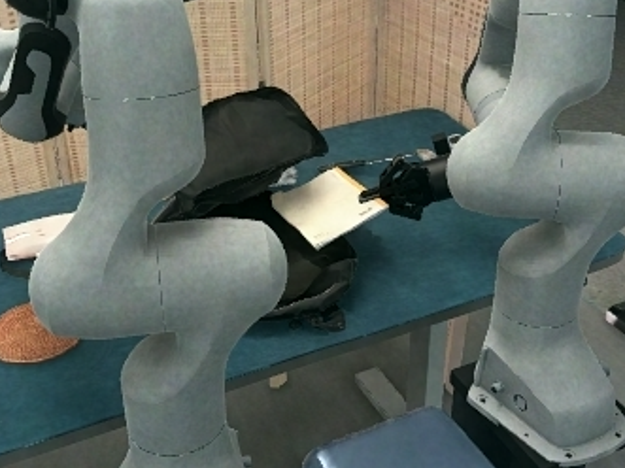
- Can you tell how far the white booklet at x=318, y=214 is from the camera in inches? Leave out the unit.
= 58.1
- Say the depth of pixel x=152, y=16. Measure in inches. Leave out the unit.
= 28.6
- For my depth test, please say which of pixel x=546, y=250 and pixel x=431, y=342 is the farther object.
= pixel x=431, y=342
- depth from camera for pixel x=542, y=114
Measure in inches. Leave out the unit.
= 37.8
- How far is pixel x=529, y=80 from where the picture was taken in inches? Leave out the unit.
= 38.1
